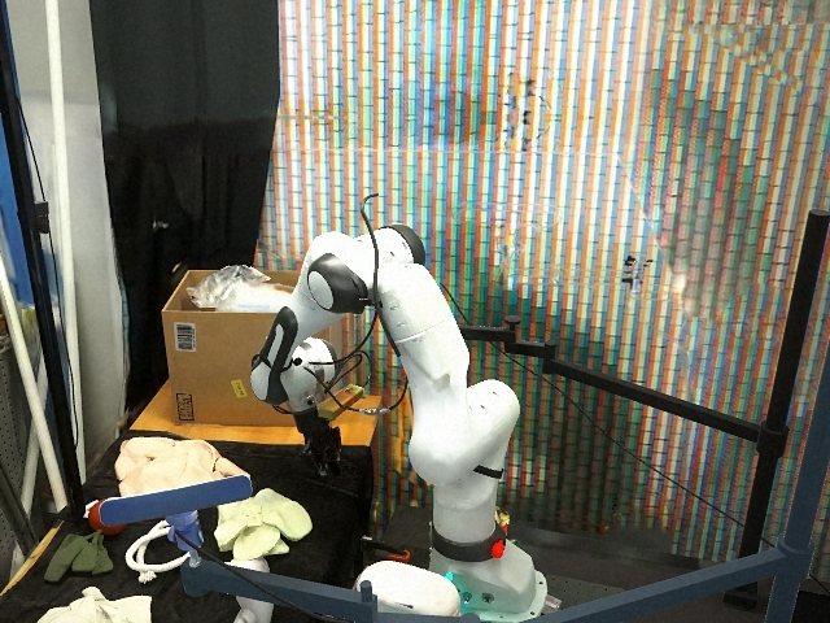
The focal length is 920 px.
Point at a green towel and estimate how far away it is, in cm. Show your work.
Pixel: (265, 515)
Edge pixels: (216, 542), (305, 510)
Size in pixels = sqrt((305 - 216)**2 + (542 - 510)**2) = 95 px
Physical size ~ 20.1 cm
Distance from the camera = focal length * physical size / size in pixels = 920 * 20.1 / 95 = 194.7 cm
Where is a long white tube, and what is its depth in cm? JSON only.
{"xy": [59, 493], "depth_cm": 265.7}
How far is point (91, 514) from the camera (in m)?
1.88
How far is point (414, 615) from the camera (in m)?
1.08
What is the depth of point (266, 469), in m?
2.12
